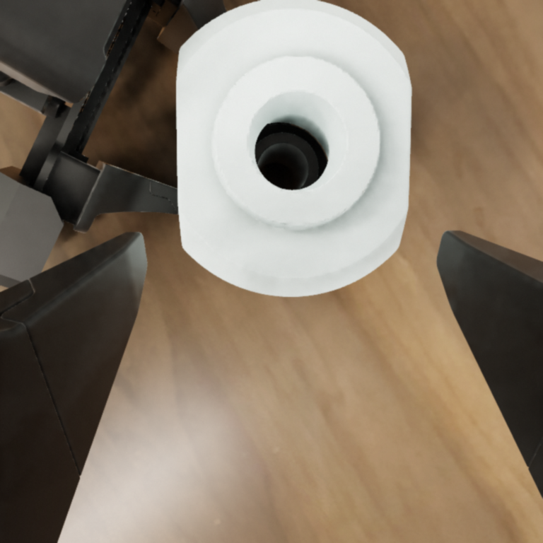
**Can you tell if pixel [287, 430] is more than 600 mm away from the camera? (Y/N)**
N.

**depth of pixel [140, 268]
Use millimetres. Number only.**
110

**quick q: pixel [41, 177] farther from cam than pixel [175, 381]? (Y/N)**
N.

**Assess if pixel [70, 536] is at a larger distance from the camera than pixel [196, 59]. (Y/N)**
Y.

